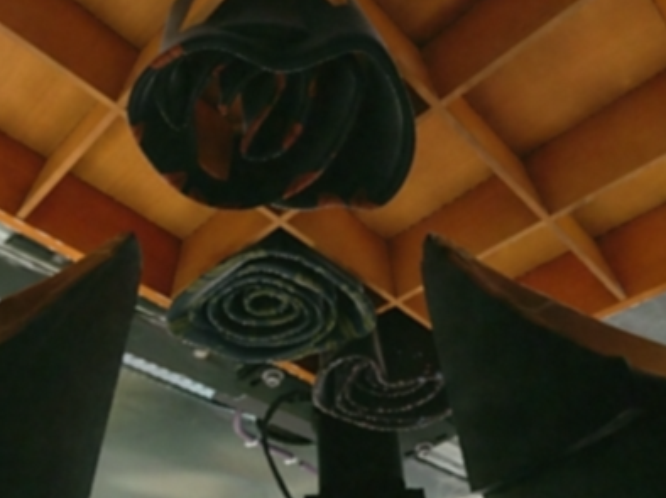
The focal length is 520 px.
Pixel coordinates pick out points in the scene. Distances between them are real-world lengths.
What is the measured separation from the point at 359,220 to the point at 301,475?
14.55 inches

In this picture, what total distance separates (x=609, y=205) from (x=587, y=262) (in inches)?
2.06

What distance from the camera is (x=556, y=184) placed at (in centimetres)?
24.8

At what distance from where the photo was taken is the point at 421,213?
0.295m

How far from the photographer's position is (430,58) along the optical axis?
0.212 metres

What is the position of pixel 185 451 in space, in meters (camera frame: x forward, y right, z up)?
(0.514, -0.145, -0.191)

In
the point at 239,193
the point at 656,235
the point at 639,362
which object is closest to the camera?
the point at 639,362

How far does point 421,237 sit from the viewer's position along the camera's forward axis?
0.959ft

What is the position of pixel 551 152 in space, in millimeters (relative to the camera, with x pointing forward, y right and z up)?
(259, 105, 49)

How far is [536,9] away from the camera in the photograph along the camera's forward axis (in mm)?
180

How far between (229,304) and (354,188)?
0.389ft

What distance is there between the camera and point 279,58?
6.09 inches

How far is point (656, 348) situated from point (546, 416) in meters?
0.019

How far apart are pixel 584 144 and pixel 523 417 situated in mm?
190

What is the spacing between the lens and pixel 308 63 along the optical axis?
0.153 meters

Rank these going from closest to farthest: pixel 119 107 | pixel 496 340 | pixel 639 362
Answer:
pixel 639 362
pixel 496 340
pixel 119 107

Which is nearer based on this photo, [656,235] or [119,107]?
[119,107]

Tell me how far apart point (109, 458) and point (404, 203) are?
0.417m

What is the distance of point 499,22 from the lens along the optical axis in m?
0.191

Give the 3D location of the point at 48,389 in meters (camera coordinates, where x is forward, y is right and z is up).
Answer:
(0.095, -0.053, -0.025)

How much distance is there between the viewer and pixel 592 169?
239 millimetres

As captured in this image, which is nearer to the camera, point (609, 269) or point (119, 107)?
point (119, 107)

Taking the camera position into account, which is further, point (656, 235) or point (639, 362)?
point (656, 235)
